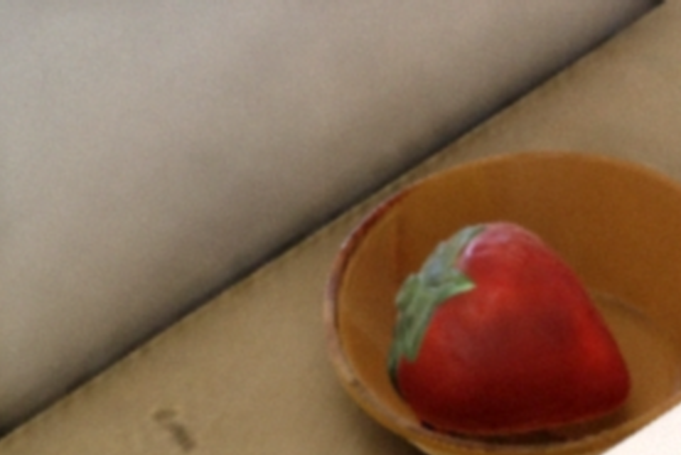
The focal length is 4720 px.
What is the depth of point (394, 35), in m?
0.910
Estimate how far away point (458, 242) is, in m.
0.861
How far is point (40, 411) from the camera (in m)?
0.903
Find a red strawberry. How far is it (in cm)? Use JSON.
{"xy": [463, 333], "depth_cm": 84.9}
